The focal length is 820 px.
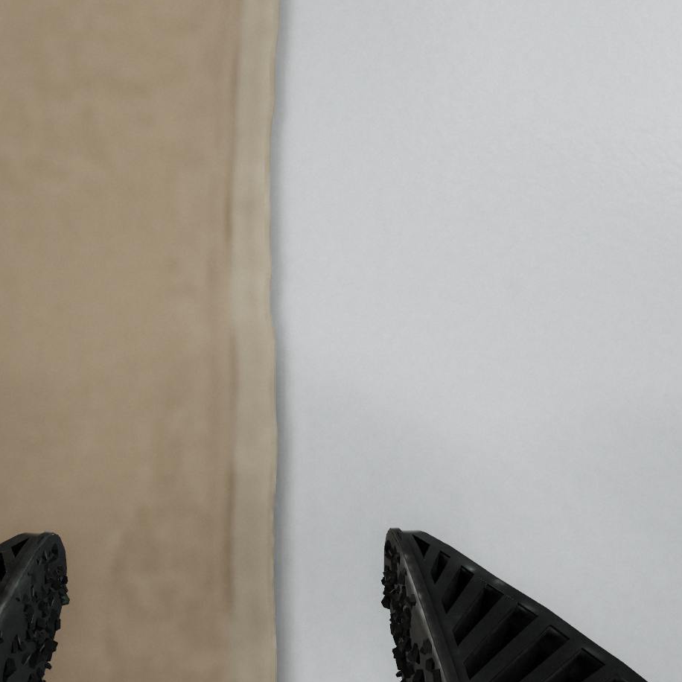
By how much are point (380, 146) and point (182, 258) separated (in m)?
0.049

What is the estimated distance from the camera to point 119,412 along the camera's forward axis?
0.155 metres

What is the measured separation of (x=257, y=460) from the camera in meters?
0.154

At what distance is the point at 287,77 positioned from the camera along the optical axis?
180mm

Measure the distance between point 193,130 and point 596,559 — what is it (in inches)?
4.62

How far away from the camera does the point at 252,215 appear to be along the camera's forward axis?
167mm

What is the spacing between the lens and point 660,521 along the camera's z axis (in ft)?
0.523

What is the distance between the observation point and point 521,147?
0.178m

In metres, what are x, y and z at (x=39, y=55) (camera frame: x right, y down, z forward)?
(-0.064, -0.061, 0.173)

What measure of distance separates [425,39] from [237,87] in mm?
43

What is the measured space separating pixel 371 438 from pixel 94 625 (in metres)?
0.062

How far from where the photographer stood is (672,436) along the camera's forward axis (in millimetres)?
164

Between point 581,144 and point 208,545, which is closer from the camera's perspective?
point 208,545

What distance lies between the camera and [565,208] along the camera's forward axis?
6.88 inches

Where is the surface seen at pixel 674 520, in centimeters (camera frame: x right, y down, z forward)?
(6.4, 3.5, 16.0)

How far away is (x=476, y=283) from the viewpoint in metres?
0.170

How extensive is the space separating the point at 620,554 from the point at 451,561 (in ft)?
0.270

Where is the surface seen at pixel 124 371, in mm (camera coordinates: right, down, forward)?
(-42, 6, 157)

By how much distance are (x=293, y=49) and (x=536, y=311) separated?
0.255ft

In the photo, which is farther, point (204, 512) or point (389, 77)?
point (389, 77)

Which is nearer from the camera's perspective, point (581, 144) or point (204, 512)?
point (204, 512)
